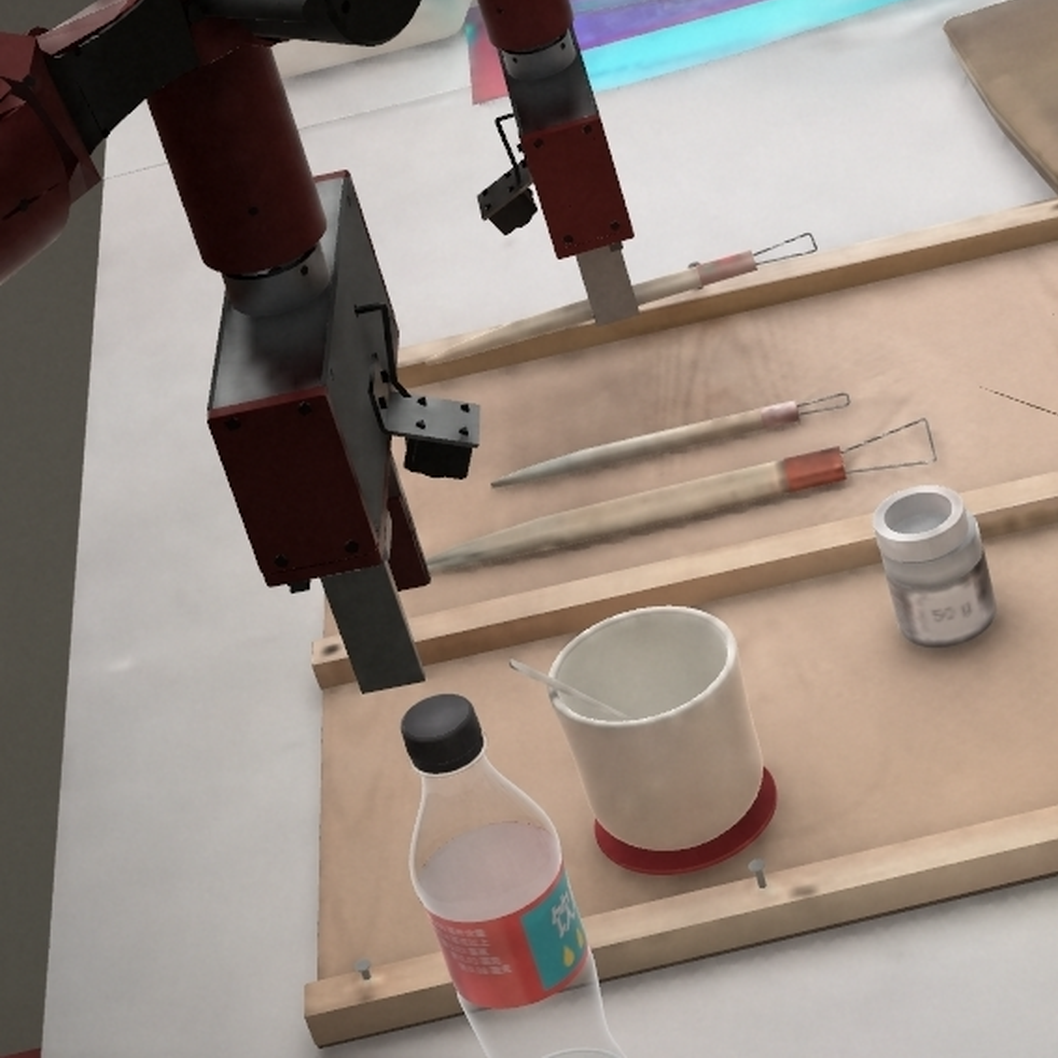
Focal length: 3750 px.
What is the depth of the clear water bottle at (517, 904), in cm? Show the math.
True size ≈ 5.8 cm
Opposite edges: (434, 931), (570, 888)
Apparent size = √((570 - 434)² + (931 - 888)²) = 143 px
Depth = focal length · true size / apparent size = 3750 · 5.8 / 143 = 152.1 cm
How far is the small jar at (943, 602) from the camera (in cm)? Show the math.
True size ≈ 4.9 cm
Opposite edges: (895, 612), (994, 593)
Apparent size = √((994 - 895)² + (612 - 593)²) = 101 px
Depth = focal length · true size / apparent size = 3750 · 4.9 / 101 = 181.9 cm
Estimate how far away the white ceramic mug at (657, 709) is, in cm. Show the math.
True size ≈ 11.5 cm
Opposite edges: (622, 614), (706, 841)
Apparent size = √((706 - 622)² + (841 - 614)²) = 242 px
Depth = focal length · true size / apparent size = 3750 · 11.5 / 242 = 178.2 cm
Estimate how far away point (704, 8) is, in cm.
240.3
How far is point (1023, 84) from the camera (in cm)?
222.2
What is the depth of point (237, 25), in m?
1.234
